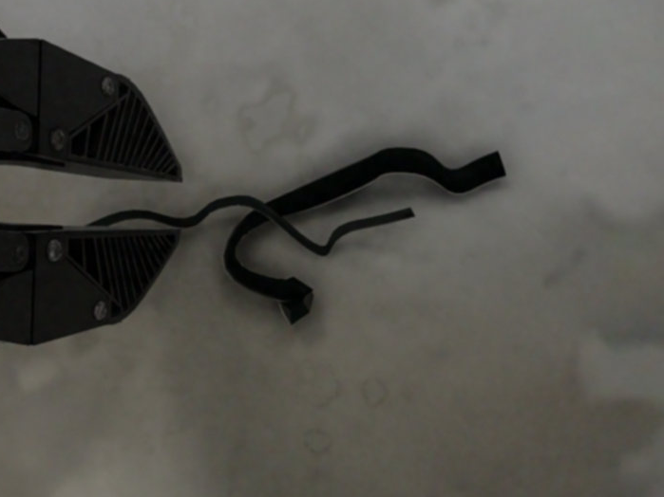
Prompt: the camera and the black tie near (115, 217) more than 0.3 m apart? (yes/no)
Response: no

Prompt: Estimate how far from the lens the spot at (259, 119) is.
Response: 0.209 m

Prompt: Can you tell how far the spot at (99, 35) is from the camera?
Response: 0.218 m

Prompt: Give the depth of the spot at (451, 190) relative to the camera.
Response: 0.193 m

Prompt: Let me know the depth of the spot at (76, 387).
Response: 0.225 m

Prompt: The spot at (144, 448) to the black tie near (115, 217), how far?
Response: 0.084 m

